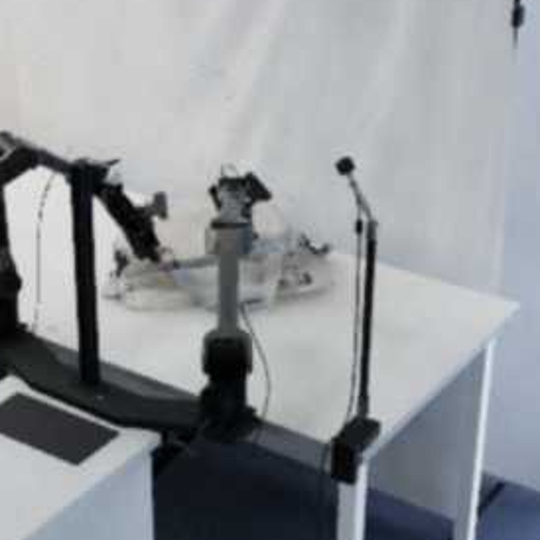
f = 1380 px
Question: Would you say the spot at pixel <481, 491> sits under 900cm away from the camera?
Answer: Yes

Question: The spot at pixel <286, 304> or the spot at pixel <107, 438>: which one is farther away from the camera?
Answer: The spot at pixel <286, 304>

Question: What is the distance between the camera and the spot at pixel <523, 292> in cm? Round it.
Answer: 360cm

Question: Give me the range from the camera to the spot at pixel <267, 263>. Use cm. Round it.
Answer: 317cm

